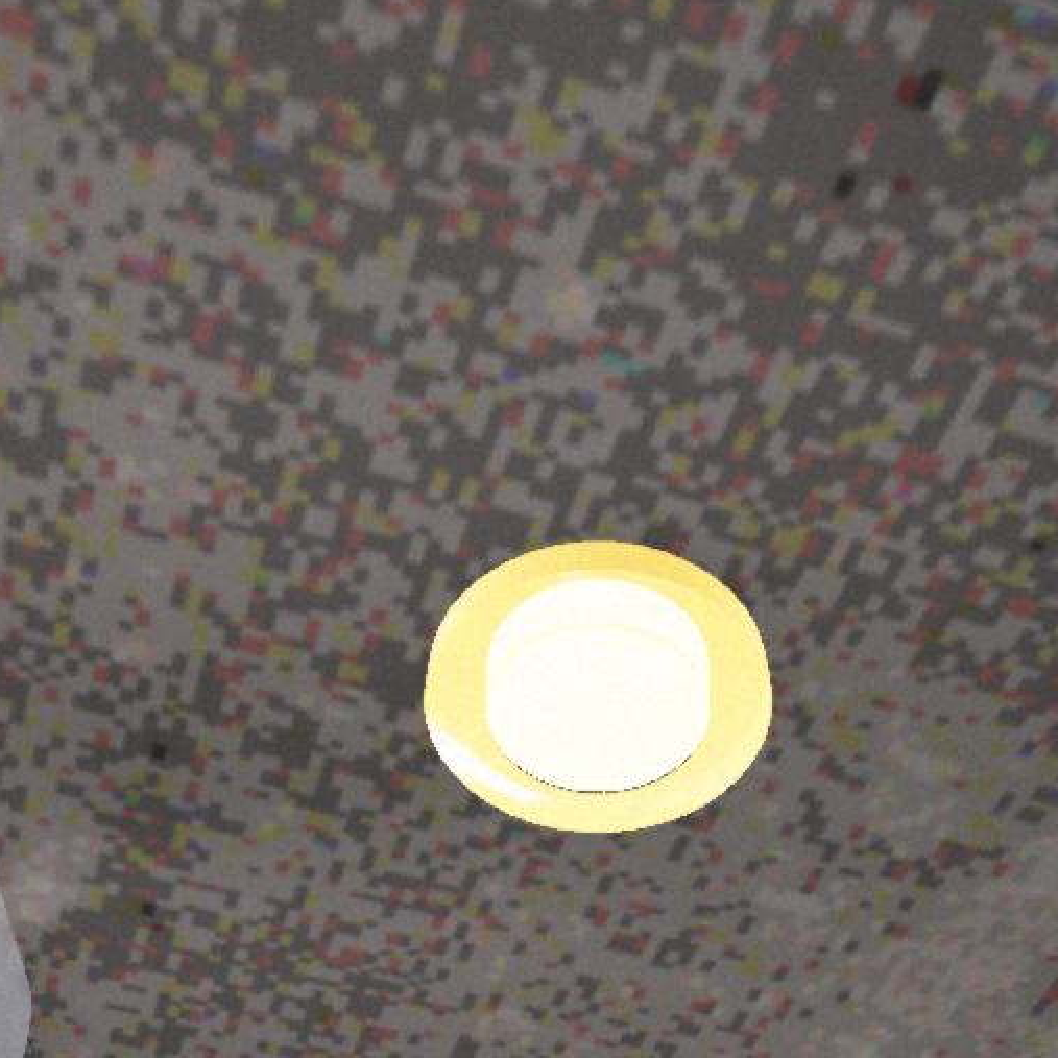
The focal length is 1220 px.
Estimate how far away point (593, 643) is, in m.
0.096
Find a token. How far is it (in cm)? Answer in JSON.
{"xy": [595, 679], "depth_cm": 9.8}
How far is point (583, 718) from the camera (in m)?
0.100
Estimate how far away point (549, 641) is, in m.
0.096
